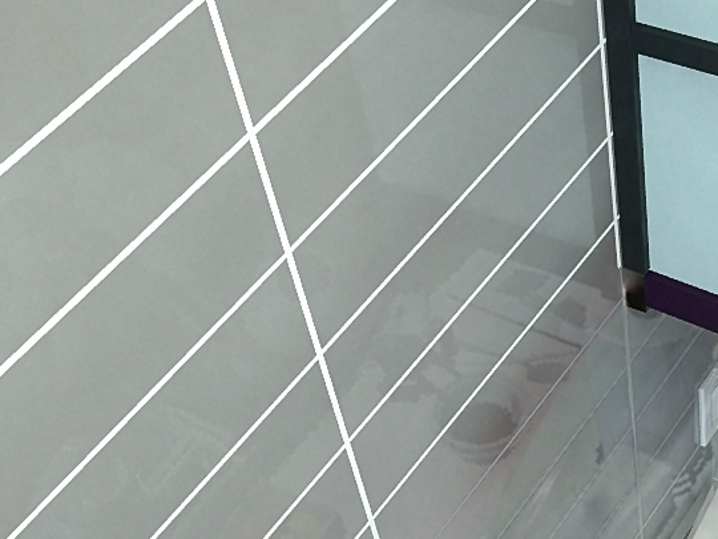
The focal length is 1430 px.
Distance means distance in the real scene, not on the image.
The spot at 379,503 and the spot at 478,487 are 171 mm apart.
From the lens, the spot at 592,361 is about 1448 mm away.
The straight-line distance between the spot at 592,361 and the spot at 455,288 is 328 mm.
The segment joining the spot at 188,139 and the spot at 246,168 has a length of 62 mm.
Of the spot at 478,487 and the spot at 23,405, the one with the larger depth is the spot at 478,487.
